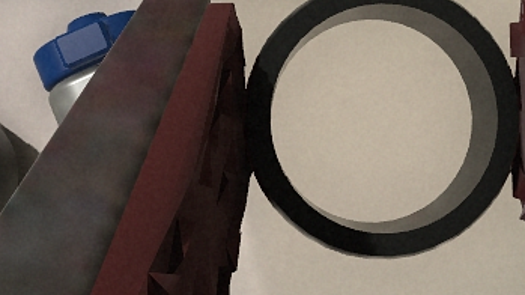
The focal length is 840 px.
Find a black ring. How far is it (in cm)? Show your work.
Position in the image: (346, 0)
Edge pixels: (242, 118), (520, 118)
Apparent size = 520 - 242 = 278 px
True size ≈ 2.2 cm
Depth = focal length × true size / apparent size = 840 × 2.2 / 278 = 6.6 cm
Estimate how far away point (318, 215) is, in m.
0.066
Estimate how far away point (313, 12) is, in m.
0.067
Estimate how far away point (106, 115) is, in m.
0.051
